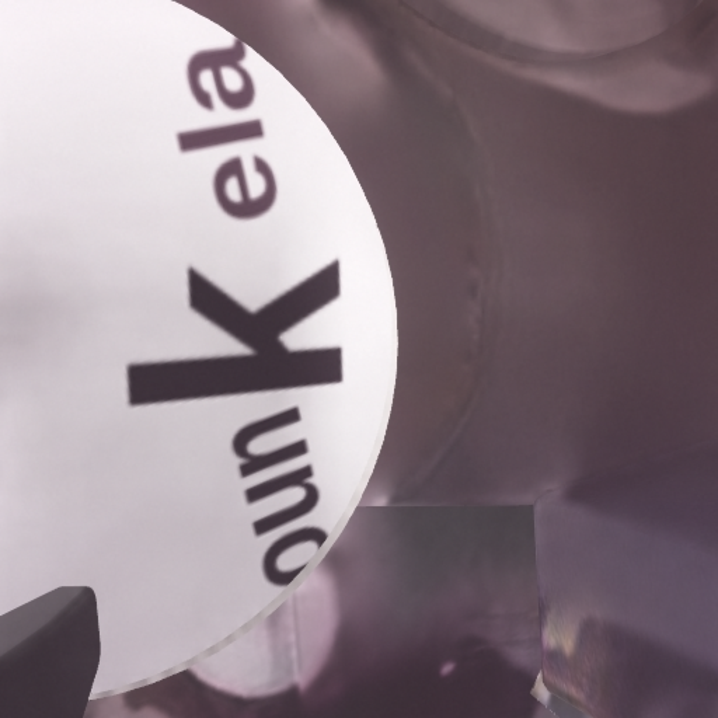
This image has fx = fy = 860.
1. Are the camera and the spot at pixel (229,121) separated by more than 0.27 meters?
no
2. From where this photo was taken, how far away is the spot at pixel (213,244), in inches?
6.9 inches
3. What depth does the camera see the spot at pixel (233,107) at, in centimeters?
17.4 centimeters
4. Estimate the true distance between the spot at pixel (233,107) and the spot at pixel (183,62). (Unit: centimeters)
1.3 centimeters
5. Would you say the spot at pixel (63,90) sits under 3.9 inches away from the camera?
no
